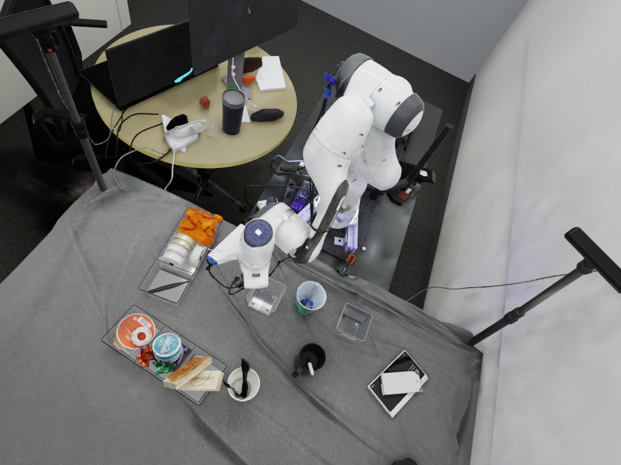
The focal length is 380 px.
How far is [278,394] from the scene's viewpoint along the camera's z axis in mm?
1164

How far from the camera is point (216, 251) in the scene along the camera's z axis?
1.045 metres

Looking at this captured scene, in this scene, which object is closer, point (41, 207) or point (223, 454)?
point (223, 454)

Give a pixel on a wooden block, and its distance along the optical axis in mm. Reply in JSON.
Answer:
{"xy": [186, 371], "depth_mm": 1057}

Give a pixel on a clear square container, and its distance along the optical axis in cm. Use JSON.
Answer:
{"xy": [264, 304], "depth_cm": 129.1}

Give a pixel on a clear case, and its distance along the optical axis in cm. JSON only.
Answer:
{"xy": [344, 329], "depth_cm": 131.3}

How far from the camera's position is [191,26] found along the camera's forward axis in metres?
1.299

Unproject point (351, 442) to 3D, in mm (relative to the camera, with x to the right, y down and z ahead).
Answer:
(125, 636, 1141)

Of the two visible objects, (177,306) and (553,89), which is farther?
(553,89)

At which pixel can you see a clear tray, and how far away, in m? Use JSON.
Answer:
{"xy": [172, 296], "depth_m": 1.234}

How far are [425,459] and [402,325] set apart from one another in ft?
1.379

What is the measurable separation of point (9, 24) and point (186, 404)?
995 millimetres

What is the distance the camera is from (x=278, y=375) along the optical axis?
3.905 ft

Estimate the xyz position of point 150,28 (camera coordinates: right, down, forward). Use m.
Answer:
(-0.761, -0.971, 1.864)

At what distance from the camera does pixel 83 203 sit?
1.320 meters

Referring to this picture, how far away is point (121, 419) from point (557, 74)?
7.301 ft

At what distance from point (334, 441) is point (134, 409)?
577 mm

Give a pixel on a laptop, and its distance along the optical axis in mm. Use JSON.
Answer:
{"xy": [130, 61], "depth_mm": 1453}

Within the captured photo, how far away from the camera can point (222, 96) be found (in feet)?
4.948

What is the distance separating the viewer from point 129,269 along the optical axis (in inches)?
49.04

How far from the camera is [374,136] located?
3.350 feet

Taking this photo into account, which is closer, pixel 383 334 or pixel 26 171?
pixel 383 334
